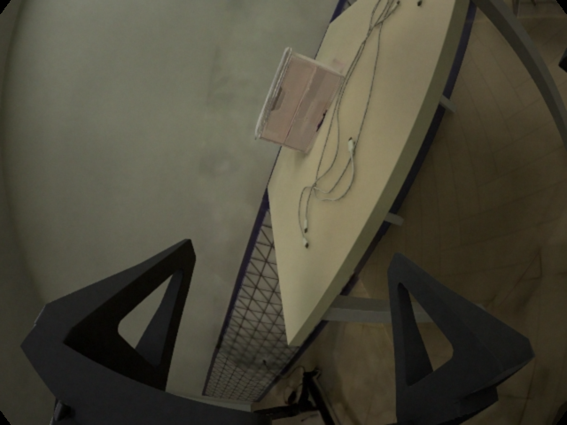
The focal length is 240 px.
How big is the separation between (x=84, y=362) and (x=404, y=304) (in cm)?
11.7

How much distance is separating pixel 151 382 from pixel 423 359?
0.12 m

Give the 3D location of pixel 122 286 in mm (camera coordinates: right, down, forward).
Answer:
(-51, 24, 62)

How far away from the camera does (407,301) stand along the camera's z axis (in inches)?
3.69

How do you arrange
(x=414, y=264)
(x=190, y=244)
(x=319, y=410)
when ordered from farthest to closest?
1. (x=319, y=410)
2. (x=190, y=244)
3. (x=414, y=264)

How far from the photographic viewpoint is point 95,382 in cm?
3.0

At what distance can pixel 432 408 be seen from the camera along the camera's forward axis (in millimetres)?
50

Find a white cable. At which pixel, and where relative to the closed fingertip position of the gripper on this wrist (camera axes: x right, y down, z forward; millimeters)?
[306,222], offset (41, -1, 361)

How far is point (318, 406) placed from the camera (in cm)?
108.3

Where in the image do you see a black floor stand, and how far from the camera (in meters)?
(320,405), 1.086 meters

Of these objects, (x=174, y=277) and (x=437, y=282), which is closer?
(x=437, y=282)

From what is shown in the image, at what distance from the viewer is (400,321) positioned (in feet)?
0.29

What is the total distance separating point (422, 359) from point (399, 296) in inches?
1.26

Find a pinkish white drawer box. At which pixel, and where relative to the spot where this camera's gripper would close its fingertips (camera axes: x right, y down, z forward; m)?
(316, 79), offset (0.071, -0.323, 0.367)

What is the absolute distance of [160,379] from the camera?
0.251 ft

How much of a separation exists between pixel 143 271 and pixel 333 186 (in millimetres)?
355

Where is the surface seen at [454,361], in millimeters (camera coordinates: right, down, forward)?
(52, 45, 49)

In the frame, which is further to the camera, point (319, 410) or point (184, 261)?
point (319, 410)

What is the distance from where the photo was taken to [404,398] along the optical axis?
0.227 feet

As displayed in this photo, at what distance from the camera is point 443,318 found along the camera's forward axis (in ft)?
0.20
